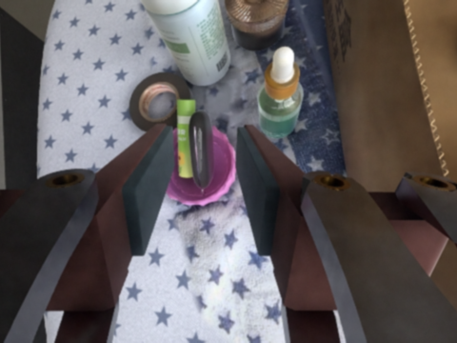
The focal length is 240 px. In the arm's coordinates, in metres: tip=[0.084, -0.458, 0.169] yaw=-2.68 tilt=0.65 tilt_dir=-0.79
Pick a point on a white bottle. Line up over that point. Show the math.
White bottle: at (195, 38)
Going straight down, the gripper lands at: (234, 182)
Error right in the picture: about -0.018 m
Error up in the picture: about 0.094 m
Picture right, in the arm's axes = (cos(yaw), sin(yaw)) = (cos(-2.68), sin(-2.68)) = (-0.895, -0.445)
Picture up, in the arm's axes = (-sin(yaw), cos(yaw)) = (0.445, -0.895)
Move = error right * picture right + error up * picture up = -0.018 * (-0.895, -0.445) + 0.094 * (0.445, -0.895) = (0.058, -0.076) m
New position = tip + move = (0.084, -0.458) + (0.058, -0.076) = (0.142, -0.534) m
Length of the move = sqrt(0.058^2 + (-0.076)^2) = 0.096 m
Lined up already (within 0.02 m)? 0.096 >= 0.02, so no
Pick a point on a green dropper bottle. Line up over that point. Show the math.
Green dropper bottle: at (282, 122)
Going straight down, the gripper lands at: (234, 182)
Error right in the picture: about 0.039 m
Error up in the picture: about 0.035 m
Picture right, in the arm's axes = (cos(yaw), sin(yaw)) = (cos(-2.68), sin(-2.68)) = (-0.895, -0.445)
Picture up, in the arm's axes = (-sin(yaw), cos(yaw)) = (0.445, -0.895)
Move = error right * picture right + error up * picture up = 0.039 * (-0.895, -0.445) + 0.035 * (0.445, -0.895) = (-0.019, -0.049) m
New position = tip + move = (0.084, -0.458) + (-0.019, -0.049) = (0.065, -0.507) m
Length of the move = sqrt((-0.019)^2 + (-0.049)^2) = 0.053 m
Lined up already (within 0.02 m)? 0.053 >= 0.02, so no
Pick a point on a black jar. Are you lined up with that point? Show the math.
Black jar: at (244, 41)
Going straight down, the gripper lands at: (234, 182)
Error right in the picture: about 0.012 m
Error up in the picture: about 0.126 m
Picture right, in the arm's axes = (cos(yaw), sin(yaw)) = (cos(-2.68), sin(-2.68)) = (-0.895, -0.445)
Picture up, in the arm's axes = (-sin(yaw), cos(yaw)) = (0.445, -0.895)
Move = error right * picture right + error up * picture up = 0.012 * (-0.895, -0.445) + 0.126 * (0.445, -0.895) = (0.045, -0.118) m
New position = tip + move = (0.084, -0.458) + (0.045, -0.118) = (0.129, -0.576) m
Length of the move = sqrt(0.045^2 + (-0.118)^2) = 0.126 m
Lined up (within 0.02 m)? 0.126 >= 0.02, so no
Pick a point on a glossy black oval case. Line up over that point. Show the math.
Glossy black oval case: at (200, 138)
Going straight down, the gripper lands at: (234, 182)
Error right in the picture: about -0.018 m
Error up in the picture: about 0.026 m
Picture right, in the arm's axes = (cos(yaw), sin(yaw)) = (cos(-2.68), sin(-2.68)) = (-0.895, -0.445)
Picture up, in the arm's axes = (-sin(yaw), cos(yaw)) = (0.445, -0.895)
Move = error right * picture right + error up * picture up = -0.018 * (-0.895, -0.445) + 0.026 * (0.445, -0.895) = (0.028, -0.015) m
New position = tip + move = (0.084, -0.458) + (0.028, -0.015) = (0.112, -0.473) m
Length of the move = sqrt(0.028^2 + (-0.015)^2) = 0.032 m
Lined up already (within 0.02 m)? 0.032 >= 0.02, so no
